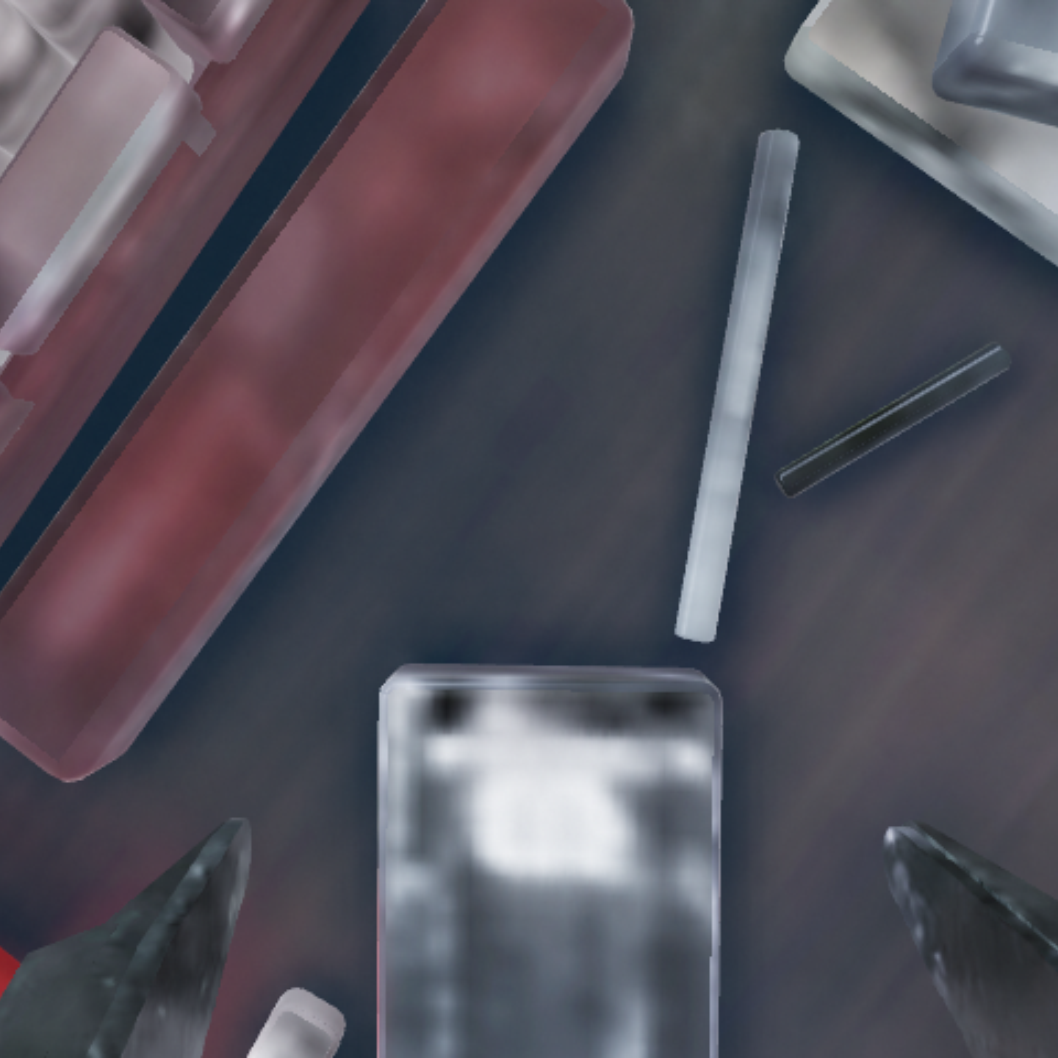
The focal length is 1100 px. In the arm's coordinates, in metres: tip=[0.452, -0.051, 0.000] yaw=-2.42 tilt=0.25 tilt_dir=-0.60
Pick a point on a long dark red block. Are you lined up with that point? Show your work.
Long dark red block: pixel (184, 497)
Where the gripper would land: (560, 759)
Offset right in the image ~ -0.057 m
Offset up in the image ~ 0.041 m
Image right, in the arm's axes = (cos(yaw), sin(yaw)) = (cos(-2.42), sin(-2.42)) = (-0.751, -0.661)
Image up, in the arm's axes = (-sin(yaw), cos(yaw)) = (0.661, -0.751)
Move = offset right * image right + offset up * image up = -0.057 * (-0.751, -0.661) + 0.041 * (0.661, -0.751) = (0.070, 0.007) m
Target = tip + move = (0.452, -0.051) + (0.070, 0.007) = (0.522, -0.044) m
Length of the move = sqrt(0.070**2 + 0.007**2) = 0.070 m
Lined up (within 0.02 m)? 0.070 >= 0.02, so no
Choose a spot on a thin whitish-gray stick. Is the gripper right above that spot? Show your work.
Thin whitish-gray stick: pixel (732, 441)
Where the gripper would land: (560, 759)
Offset right in the image ~ 0.028 m
Offset up in the image ~ 0.050 m
Image right, in the arm's axes = (cos(yaw), sin(yaw)) = (cos(-2.42), sin(-2.42)) = (-0.751, -0.661)
Image up, in the arm's axes = (-sin(yaw), cos(yaw)) = (0.661, -0.751)
Move = offset right * image right + offset up * image up = 0.028 * (-0.751, -0.661) + 0.050 * (0.661, -0.751) = (0.012, -0.056) m
Target = tip + move = (0.452, -0.051) + (0.012, -0.056) = (0.464, -0.107) m
Length of the move = sqrt(0.012**2 + (-0.056)**2) = 0.057 m
Lined up (within 0.02 m)? 0.057 >= 0.02, so no
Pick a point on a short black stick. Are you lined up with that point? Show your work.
Short black stick: pixel (838, 450)
Where the gripper would land: (560, 759)
Offset right in the image ~ 0.045 m
Offset up in the image ~ 0.048 m
Image right, in the arm's axes = (cos(yaw), sin(yaw)) = (cos(-2.42), sin(-2.42)) = (-0.751, -0.661)
Image up, in the arm's axes = (-sin(yaw), cos(yaw)) = (0.661, -0.751)
Move = offset right * image right + offset up * image up = 0.045 * (-0.751, -0.661) + 0.048 * (0.661, -0.751) = (-0.002, -0.066) m
Target = tip + move = (0.452, -0.051) + (-0.002, -0.066) = (0.450, -0.117) m
Length of the move = sqrt((-0.002)**2 + (-0.066)**2) = 0.066 m
Lined up (within 0.02 m)? 0.066 >= 0.02, so no
